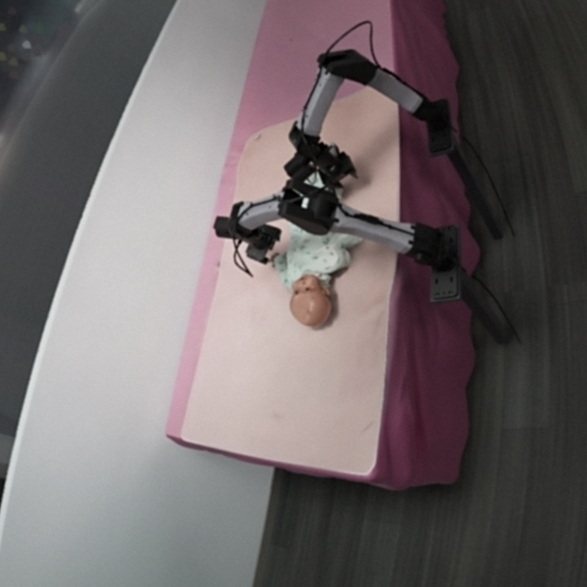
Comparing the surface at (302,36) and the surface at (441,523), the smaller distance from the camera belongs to the surface at (441,523).
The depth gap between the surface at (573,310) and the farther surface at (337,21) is 0.9 feet.
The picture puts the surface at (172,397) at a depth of 5.2 feet.
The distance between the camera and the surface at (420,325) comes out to 4.3 feet.
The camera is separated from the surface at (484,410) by 5.4 feet.
